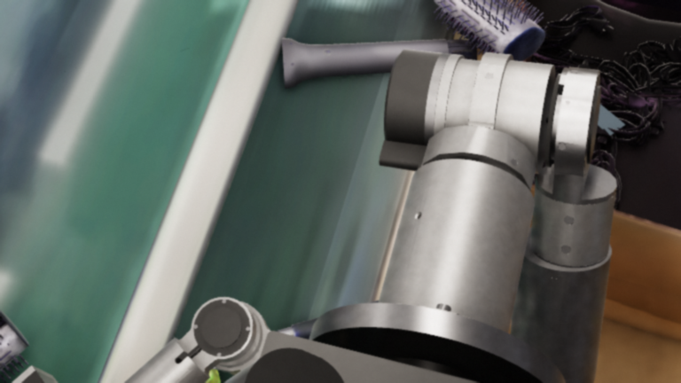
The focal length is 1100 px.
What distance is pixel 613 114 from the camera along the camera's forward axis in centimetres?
176.6

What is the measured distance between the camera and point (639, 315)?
148.0 centimetres

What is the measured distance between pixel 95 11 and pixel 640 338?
850mm

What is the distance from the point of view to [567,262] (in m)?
0.760

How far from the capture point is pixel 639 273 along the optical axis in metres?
1.391

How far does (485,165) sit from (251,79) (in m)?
0.702

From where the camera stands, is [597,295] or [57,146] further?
[57,146]

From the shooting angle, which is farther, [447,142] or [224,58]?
[224,58]

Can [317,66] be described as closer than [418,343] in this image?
No

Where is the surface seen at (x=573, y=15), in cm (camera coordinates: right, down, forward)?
(40.3, -30.5, 190.7)

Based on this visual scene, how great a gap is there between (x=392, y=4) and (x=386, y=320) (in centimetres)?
87.5

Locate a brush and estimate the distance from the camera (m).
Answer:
(493, 31), 1.304 m

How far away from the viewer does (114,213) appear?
4.171 feet

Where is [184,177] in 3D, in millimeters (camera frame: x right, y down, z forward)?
(-181, -16, 1277)

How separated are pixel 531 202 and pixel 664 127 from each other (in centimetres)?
115.9

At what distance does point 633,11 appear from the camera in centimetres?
201.2

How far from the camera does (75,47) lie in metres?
1.392

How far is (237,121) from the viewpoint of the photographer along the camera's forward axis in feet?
4.318
